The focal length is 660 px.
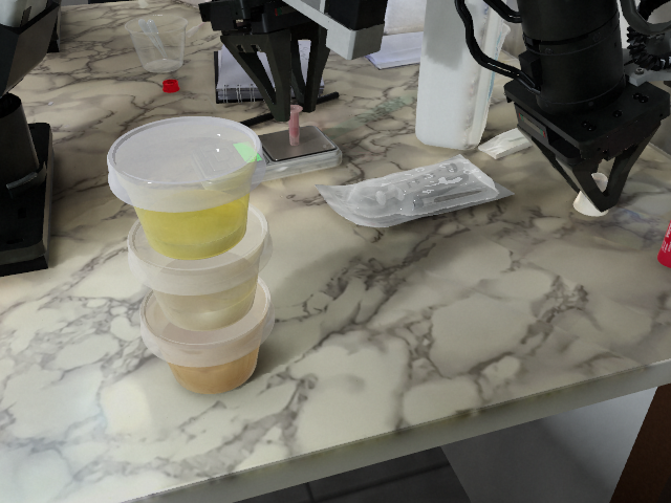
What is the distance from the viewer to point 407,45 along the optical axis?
796mm

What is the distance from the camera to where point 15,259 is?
0.43 meters

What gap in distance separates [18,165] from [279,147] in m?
0.20

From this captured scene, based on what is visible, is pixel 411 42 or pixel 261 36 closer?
pixel 261 36

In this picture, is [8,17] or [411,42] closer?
[8,17]

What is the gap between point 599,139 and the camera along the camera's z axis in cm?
41.2

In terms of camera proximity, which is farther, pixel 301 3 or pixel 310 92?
pixel 310 92

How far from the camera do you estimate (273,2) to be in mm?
475

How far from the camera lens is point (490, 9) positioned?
51.8cm

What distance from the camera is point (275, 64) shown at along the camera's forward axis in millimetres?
499

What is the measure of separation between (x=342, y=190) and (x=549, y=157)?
0.520 ft

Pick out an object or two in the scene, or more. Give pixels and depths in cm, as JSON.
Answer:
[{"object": "clear plastic packet", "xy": [377, 198], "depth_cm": 49.9}, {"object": "clear plastic cup", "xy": [172, 35], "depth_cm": 72.3}, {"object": "open red vial", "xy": [669, 255], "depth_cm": 44.9}]

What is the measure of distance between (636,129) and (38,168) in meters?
0.42

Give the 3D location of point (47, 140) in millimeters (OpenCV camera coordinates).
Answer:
(-240, -92, 551)

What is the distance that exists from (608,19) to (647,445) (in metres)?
0.38

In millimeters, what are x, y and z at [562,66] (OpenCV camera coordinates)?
(141, -115, 410)

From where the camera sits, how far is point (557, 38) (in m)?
0.40

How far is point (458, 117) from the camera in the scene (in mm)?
573
